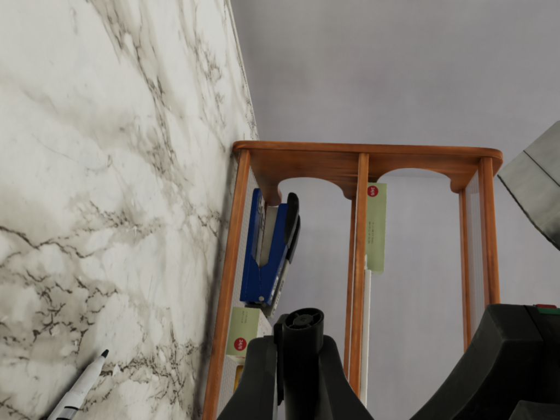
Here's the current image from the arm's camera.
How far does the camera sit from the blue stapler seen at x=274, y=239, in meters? 0.593
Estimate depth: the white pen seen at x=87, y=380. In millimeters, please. 254
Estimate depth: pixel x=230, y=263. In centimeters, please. 50.7
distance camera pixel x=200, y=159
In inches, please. 17.9
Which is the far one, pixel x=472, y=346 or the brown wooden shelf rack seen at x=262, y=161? brown wooden shelf rack seen at x=262, y=161
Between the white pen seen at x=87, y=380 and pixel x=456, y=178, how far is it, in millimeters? 468
